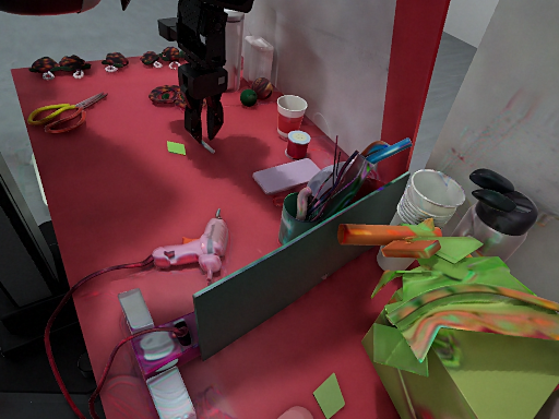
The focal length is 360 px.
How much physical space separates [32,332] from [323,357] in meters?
0.752

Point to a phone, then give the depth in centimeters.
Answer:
(275, 175), 76.4 centimeters

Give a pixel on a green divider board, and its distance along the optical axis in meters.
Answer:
(273, 289), 0.496 meters

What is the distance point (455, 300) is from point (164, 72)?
37.56 inches

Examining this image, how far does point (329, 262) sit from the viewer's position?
0.578 meters

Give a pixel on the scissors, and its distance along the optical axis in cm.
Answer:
[90,102], 85.8 cm

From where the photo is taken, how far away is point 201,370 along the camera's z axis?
0.480 meters

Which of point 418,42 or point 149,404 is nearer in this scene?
point 149,404

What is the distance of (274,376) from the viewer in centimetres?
48.7

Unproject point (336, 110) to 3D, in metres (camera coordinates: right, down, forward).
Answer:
(0.133, -0.230, 0.840)

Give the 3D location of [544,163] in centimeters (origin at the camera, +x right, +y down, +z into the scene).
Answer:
(34.8, -6.1, 47.5)

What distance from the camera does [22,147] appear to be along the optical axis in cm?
177.2

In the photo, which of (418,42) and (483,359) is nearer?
(483,359)

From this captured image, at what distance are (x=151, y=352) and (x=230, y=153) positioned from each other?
0.475 meters

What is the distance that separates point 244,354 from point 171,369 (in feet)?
0.328

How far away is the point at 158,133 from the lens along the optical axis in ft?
2.708

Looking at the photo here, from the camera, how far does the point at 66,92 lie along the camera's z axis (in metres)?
0.891

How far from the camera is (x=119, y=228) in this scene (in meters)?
0.624

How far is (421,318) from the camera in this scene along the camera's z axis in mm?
372

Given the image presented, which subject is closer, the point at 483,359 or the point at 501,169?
the point at 483,359

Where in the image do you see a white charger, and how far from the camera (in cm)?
(171, 404), 42.2 cm
